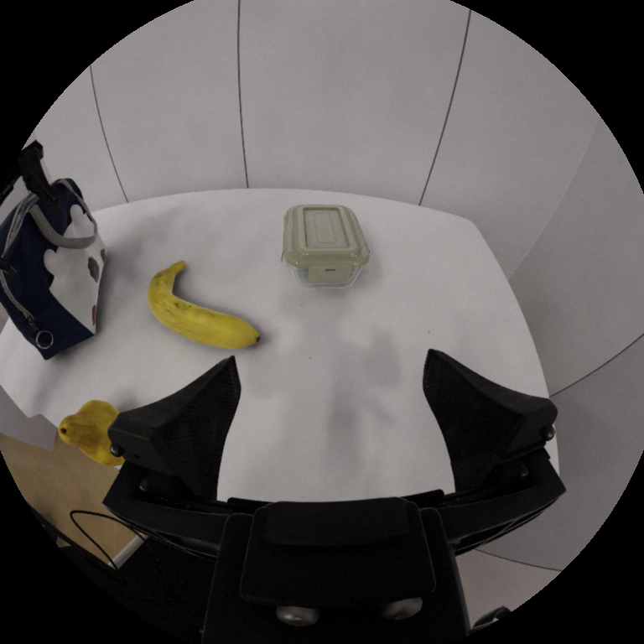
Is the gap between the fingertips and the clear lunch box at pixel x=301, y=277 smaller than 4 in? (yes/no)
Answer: no
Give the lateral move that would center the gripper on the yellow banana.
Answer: The arm's lateral step to align the jaws with the yellow banana is 5.8 in to the left.
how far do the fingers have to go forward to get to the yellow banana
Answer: The forward distance from the fingertips along the gripper's pointing direction to the yellow banana is 4.2 in.
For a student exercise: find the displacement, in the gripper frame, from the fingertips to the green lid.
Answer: Relative to the gripper's fingertips, the green lid is positioned 0.2 in to the left, 1.8 in up and 6.8 in forward.
